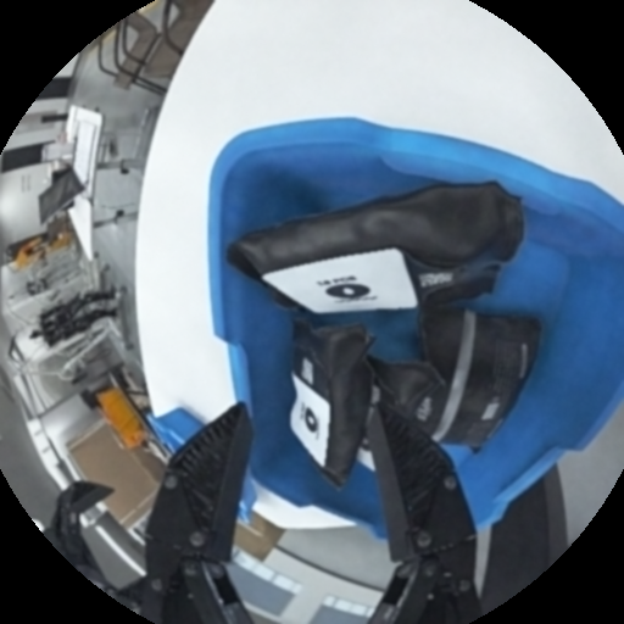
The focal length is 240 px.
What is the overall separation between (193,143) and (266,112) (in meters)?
0.099

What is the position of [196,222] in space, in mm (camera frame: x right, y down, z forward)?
(-123, -95, 224)

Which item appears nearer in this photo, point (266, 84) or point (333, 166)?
point (333, 166)

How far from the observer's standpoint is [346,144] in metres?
0.071

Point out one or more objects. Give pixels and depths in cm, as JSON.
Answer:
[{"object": "black package", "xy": [349, 389], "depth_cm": 14.5}, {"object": "orange bin", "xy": [112, 401], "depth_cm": 99.8}]

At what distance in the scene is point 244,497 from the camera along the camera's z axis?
0.389 m

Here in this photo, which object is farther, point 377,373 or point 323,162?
point 377,373

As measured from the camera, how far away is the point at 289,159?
9.4 cm

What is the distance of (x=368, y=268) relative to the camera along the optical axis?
9.8 centimetres

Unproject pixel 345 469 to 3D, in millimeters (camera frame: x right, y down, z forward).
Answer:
(27, 127, 163)

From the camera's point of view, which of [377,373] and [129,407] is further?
[129,407]

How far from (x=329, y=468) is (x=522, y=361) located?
16.0 centimetres

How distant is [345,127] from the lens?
0.067 m

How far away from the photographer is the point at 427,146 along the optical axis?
0.214 ft

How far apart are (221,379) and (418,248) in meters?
0.308

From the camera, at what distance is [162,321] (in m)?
0.339

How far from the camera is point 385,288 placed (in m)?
0.112

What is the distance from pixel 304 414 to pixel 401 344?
3.75 inches
